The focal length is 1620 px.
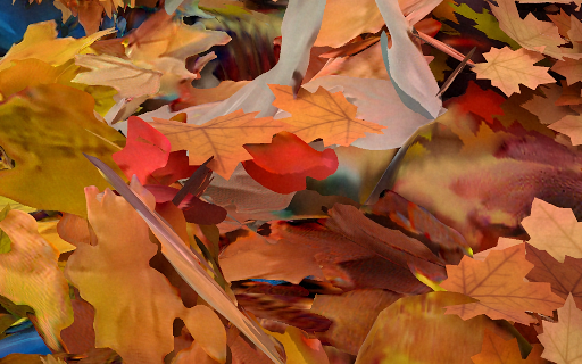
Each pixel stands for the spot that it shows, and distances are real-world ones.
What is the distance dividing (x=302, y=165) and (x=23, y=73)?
15.37 inches

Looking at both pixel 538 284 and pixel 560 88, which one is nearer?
pixel 538 284

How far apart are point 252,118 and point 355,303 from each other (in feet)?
0.673

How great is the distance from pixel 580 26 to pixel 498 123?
0.111m

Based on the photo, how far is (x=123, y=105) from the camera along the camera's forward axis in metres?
1.188

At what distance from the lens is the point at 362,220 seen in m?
1.068

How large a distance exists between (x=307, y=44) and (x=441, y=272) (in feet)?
0.578

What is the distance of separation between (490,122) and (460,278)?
0.240 m

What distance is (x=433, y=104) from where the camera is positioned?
1140 mm

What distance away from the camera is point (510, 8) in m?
1.214

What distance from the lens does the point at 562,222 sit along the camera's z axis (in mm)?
1108

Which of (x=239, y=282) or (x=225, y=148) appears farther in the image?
(x=239, y=282)

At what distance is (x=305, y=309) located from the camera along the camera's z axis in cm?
105.3

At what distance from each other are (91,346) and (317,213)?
211 mm

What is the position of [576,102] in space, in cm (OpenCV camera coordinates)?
(21.0, -5.8, 118.8)

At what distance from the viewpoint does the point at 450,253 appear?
1062mm

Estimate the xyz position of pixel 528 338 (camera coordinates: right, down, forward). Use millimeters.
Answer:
(147, 97, 1005)

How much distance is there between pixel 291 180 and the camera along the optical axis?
92.4 centimetres

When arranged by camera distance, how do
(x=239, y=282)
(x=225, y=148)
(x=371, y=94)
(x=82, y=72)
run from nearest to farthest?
1. (x=225, y=148)
2. (x=239, y=282)
3. (x=371, y=94)
4. (x=82, y=72)

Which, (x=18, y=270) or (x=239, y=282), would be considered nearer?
(x=18, y=270)

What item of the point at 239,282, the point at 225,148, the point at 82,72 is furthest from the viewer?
the point at 82,72

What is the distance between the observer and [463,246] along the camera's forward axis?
105.7 cm

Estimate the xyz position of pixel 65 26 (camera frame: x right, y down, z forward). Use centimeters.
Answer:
(-19.0, -13.0, 135.7)
